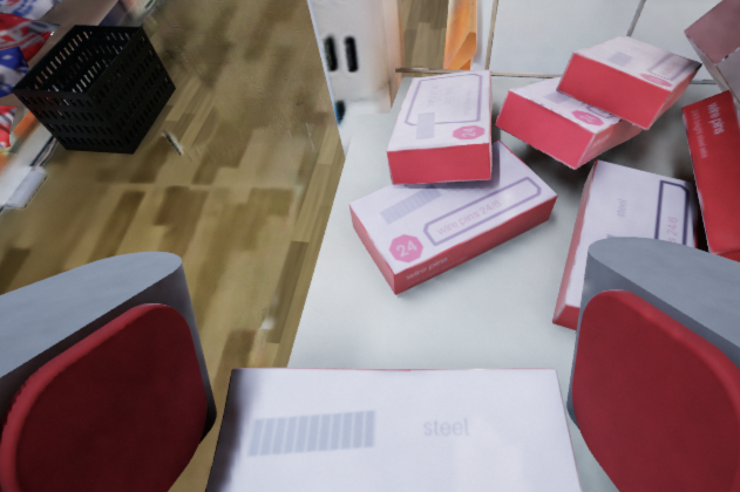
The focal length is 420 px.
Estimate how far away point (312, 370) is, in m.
0.086
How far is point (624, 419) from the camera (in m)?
0.063
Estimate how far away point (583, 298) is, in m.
0.076
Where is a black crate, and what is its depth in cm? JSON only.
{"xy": [126, 127], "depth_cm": 155.3}
